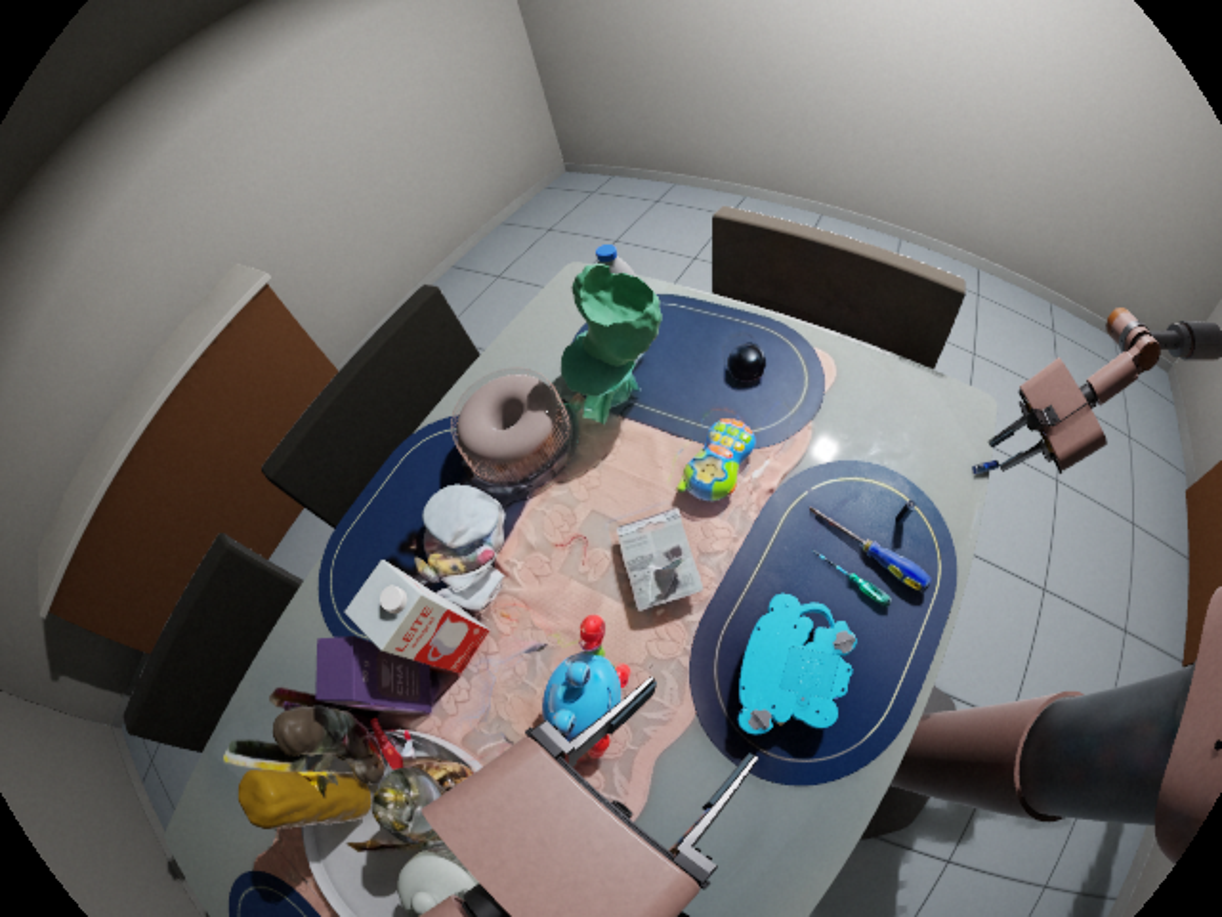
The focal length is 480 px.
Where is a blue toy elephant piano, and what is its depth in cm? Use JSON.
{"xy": [766, 631], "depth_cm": 51.3}
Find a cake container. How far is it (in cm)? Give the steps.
Location: (520, 415)
Endpoints: (460, 450), (560, 400)
Apparent size = sqrt((560 - 460)**2 + (450 - 400)**2) = 112 px
True size ~ 16.4 cm
Distance from the camera = focal length * true size / apparent size = 480 * 16.4 / 112 = 70.3 cm
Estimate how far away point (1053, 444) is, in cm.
46.3
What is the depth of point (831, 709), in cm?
44.4
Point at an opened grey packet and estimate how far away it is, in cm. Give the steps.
Location: (663, 547)
Endpoints: (626, 569), (690, 548)
Apparent size = sqrt((690 - 626)**2 + (569 - 548)**2) = 67 px
True size ~ 8.6 cm
Distance from the camera = focal length * true size / apparent size = 480 * 8.6 / 67 = 61.6 cm
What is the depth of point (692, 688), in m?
0.527
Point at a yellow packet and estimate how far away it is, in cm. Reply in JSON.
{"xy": [285, 809], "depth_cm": 34.4}
